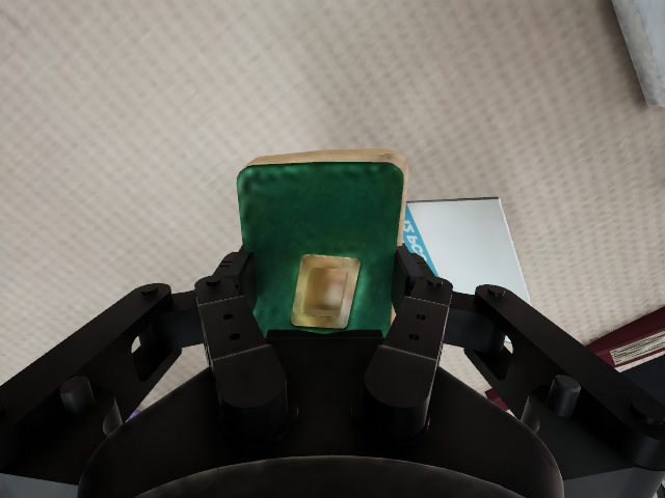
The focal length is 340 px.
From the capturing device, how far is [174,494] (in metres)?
0.029

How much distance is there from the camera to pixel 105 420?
0.236 feet

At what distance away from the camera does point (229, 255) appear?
146mm

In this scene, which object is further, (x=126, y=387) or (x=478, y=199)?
(x=478, y=199)

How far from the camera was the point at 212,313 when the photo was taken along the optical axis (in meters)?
0.087

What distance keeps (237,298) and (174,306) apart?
28 millimetres

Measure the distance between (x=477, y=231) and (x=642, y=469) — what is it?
14.8 centimetres

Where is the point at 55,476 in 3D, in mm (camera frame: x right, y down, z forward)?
(-49, 41, 60)

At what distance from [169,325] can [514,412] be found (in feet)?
0.342

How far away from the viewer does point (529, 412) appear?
77 millimetres

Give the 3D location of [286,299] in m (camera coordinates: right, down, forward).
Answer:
(-0.020, 0.022, 0.148)

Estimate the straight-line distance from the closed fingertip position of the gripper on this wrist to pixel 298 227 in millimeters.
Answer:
28

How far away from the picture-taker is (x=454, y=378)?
76mm

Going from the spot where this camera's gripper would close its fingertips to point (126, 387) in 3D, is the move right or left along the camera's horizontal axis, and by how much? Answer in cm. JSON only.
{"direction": "left", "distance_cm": 5.1}

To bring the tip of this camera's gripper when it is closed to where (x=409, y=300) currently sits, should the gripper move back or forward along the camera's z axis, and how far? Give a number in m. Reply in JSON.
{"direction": "back", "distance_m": 0.063}

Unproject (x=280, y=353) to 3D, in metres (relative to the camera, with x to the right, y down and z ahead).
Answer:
(-0.013, 0.025, 0.082)

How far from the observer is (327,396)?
2.75 inches

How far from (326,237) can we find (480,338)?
67mm

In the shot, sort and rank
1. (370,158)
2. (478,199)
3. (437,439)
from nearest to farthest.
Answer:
(437,439)
(370,158)
(478,199)

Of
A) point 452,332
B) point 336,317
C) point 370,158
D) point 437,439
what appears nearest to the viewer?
point 437,439

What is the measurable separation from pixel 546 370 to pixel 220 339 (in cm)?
7.8

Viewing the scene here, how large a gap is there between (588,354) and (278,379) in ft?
0.243

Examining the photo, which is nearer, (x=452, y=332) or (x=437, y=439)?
(x=437, y=439)

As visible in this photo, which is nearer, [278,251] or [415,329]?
[415,329]

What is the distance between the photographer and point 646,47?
0.230 meters

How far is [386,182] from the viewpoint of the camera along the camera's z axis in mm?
130

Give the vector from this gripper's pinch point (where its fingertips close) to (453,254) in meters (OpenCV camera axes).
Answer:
(0.084, -0.003, 0.068)
